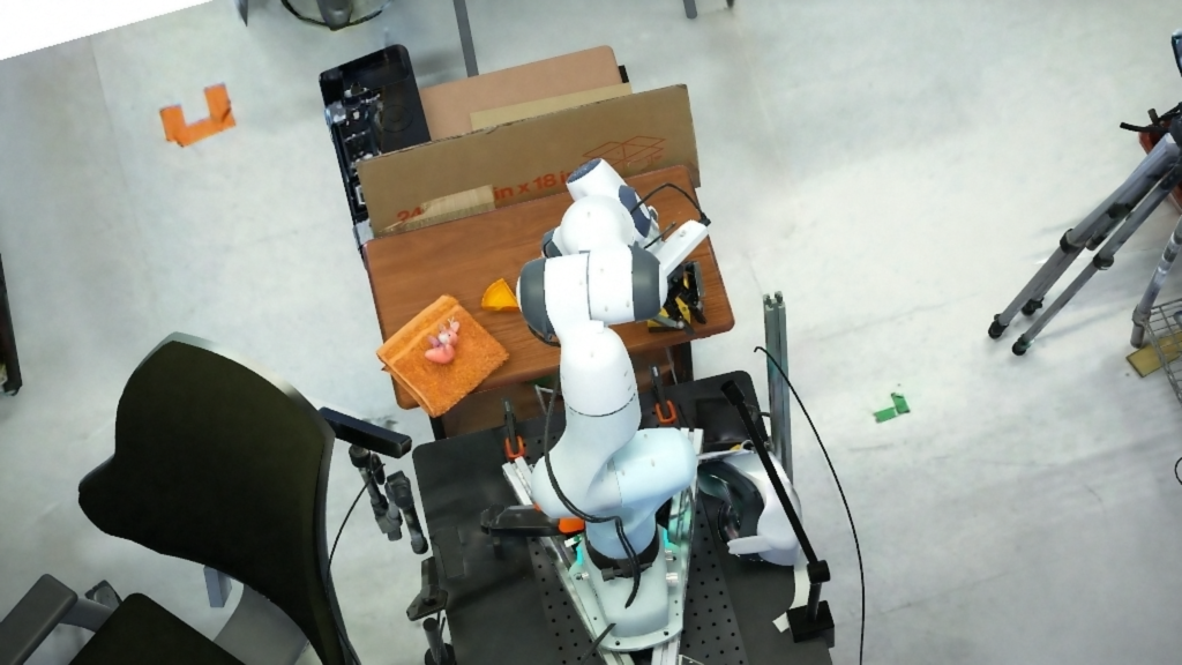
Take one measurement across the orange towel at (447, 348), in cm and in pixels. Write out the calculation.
Real size ~ 17.3 cm
Edges: (403, 387), (478, 323)
Size in the image = sqrt((478 - 403)**2 + (387 - 323)**2) = 99 px
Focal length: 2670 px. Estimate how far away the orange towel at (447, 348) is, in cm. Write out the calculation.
Depth = focal length * real size / size in the image = 2670 * 17.3 / 99 = 466.6 cm
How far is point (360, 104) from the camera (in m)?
5.021
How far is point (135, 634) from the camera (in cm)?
473.8
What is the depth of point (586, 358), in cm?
386.1
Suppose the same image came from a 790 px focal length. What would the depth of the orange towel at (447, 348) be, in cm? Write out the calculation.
Depth = focal length * real size / size in the image = 790 * 17.3 / 99 = 138.1 cm
